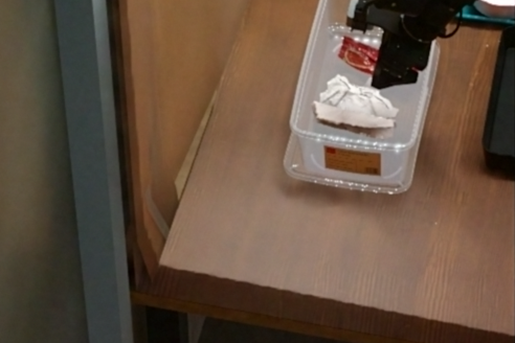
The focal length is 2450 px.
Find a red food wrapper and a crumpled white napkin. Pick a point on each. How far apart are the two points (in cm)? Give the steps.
Red food wrapper: pixel (366, 58), depth ≈ 377.5 cm
Crumpled white napkin: pixel (330, 116), depth ≈ 367.7 cm
Offset in the image plane ≈ 10.7 cm
Depth offset = 377.5 - 367.7 = 9.8 cm
Total distance = sqrt(offset in the image plane^2 + depth offset^2) = sqrt(10.7^2 + 9.8^2) = 14.5 cm
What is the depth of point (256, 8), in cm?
389.3
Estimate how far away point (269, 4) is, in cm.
389.8
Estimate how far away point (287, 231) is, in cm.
357.3
